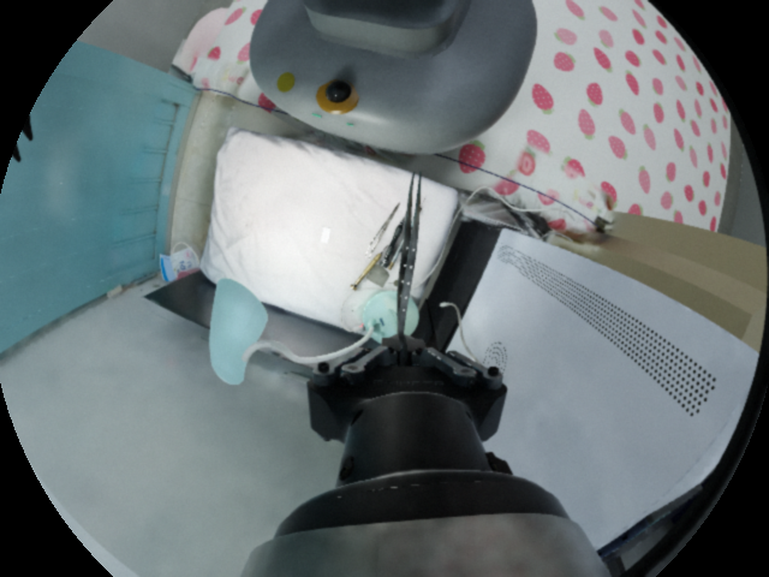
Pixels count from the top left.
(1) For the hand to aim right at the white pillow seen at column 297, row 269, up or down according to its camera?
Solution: Up.
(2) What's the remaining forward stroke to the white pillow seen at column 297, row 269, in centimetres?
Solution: 34.2 centimetres.
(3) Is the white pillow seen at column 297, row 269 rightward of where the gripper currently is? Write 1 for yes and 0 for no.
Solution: 0
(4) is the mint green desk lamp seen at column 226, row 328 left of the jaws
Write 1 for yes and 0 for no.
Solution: 1
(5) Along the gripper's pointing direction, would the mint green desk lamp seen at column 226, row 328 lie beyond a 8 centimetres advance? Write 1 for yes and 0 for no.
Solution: 0
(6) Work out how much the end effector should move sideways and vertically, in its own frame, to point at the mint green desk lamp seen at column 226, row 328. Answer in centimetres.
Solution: Left by 20.7 centimetres / down by 1.5 centimetres.
